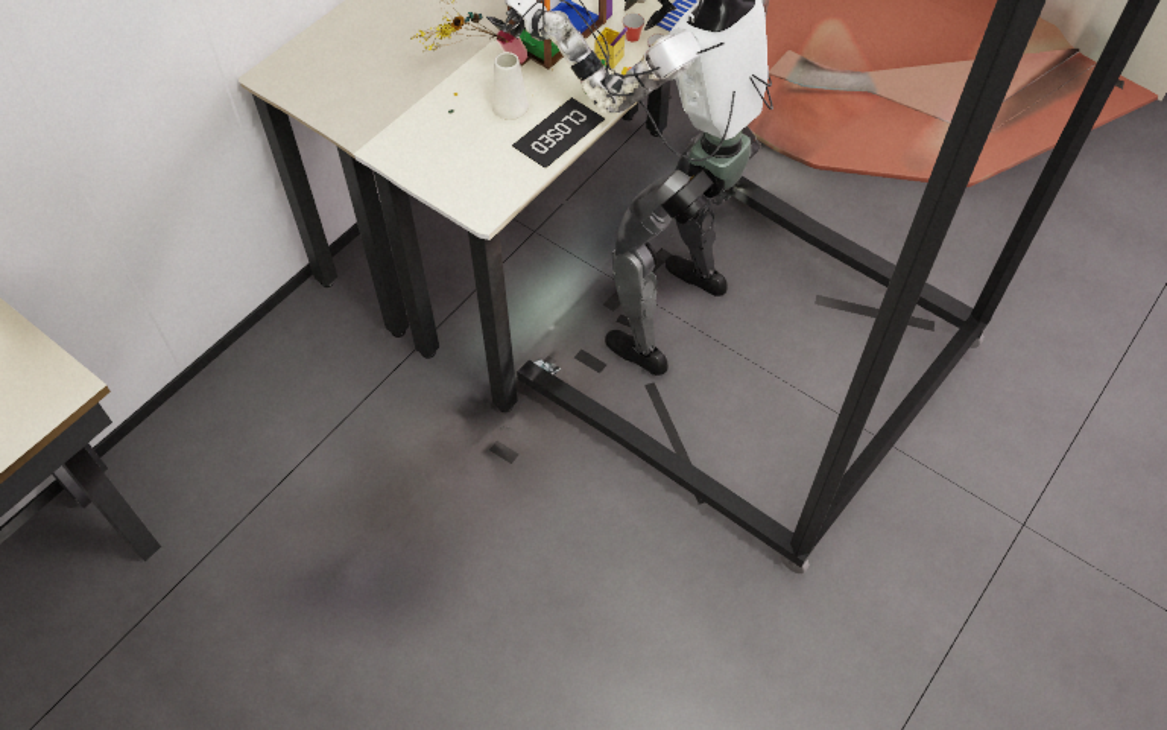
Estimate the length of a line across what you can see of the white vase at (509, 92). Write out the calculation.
True span ≈ 14.8 cm
Edge pixels: (509, 53), (509, 120)
Span in pixels = 120 - 53 = 67 px
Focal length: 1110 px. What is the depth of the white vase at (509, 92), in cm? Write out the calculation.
Distance from the camera = focal length · true span / span in pixels = 1110 · 14.8 / 67 = 245.2 cm
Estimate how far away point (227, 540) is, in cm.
281.9
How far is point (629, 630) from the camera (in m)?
2.692
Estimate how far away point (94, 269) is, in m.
2.588
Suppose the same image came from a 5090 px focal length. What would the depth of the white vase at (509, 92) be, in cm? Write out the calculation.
Distance from the camera = focal length · true span / span in pixels = 5090 · 14.8 / 67 = 1124.4 cm
